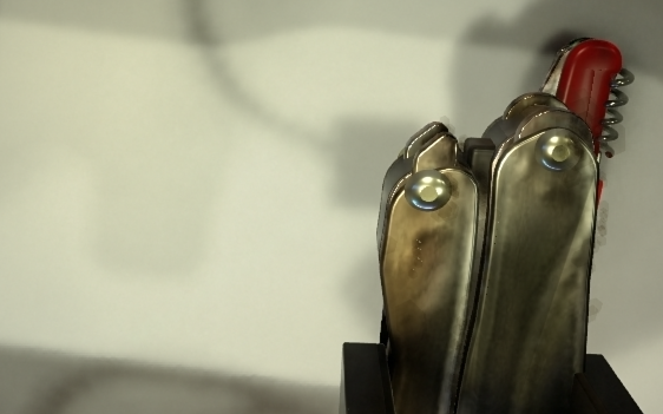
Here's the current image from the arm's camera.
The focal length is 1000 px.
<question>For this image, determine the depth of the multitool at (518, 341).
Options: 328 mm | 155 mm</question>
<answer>155 mm</answer>
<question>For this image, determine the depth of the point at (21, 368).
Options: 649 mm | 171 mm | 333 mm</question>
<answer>333 mm</answer>
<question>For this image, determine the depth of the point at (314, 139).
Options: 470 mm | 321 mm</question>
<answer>321 mm</answer>
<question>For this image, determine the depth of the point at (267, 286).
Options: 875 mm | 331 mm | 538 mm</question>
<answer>331 mm</answer>
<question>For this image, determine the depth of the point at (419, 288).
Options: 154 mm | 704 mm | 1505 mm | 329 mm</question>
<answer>154 mm</answer>
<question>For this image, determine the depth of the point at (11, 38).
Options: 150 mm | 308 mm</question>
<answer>308 mm</answer>
